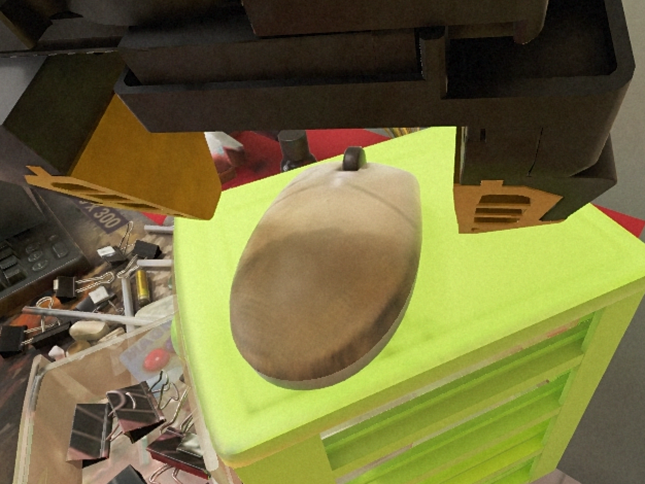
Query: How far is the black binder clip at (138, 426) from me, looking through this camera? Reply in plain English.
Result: The depth is 0.235 m.
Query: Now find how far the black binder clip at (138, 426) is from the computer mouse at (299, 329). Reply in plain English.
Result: My estimate is 0.161 m.
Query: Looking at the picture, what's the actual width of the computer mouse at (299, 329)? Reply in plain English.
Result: Just about 0.059 m.
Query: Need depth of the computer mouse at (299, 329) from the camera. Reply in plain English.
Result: 0.129 m, roughly.
